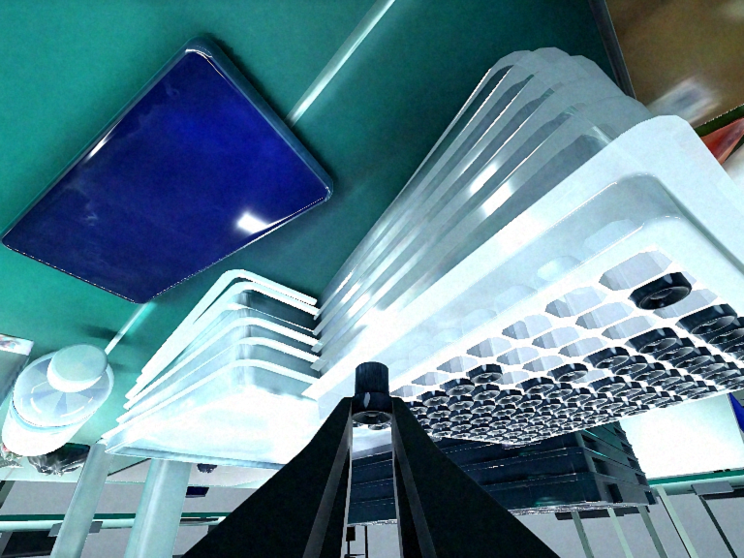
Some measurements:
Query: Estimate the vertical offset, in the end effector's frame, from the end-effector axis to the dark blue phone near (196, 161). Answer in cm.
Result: It's 7.9 cm up in the gripper's frame.
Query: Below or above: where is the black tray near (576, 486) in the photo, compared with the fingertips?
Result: In the photo, the black tray near (576, 486) is below the fingertips.
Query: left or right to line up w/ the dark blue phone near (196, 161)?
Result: Hmm, left.
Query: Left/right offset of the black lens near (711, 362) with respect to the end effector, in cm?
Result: 15.3 cm right.
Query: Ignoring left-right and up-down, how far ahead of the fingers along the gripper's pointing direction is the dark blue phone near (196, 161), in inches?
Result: Close to 2.6 in.
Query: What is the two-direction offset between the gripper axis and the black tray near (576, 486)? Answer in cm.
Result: Move 16.7 cm right and 17.1 cm down.
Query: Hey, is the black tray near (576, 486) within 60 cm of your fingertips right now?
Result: Yes.
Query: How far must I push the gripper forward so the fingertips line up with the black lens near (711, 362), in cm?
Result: Something like 3.8 cm.
